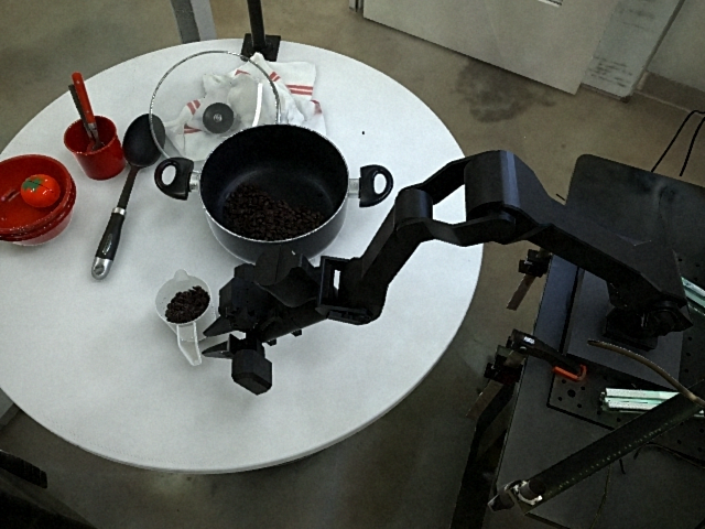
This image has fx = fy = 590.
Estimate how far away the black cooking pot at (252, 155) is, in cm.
103.0
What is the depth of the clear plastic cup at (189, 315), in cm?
83.8
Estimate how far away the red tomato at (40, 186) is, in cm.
103.2
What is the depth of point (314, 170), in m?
1.088
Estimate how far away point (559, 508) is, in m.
0.712
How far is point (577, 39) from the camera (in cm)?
208.0
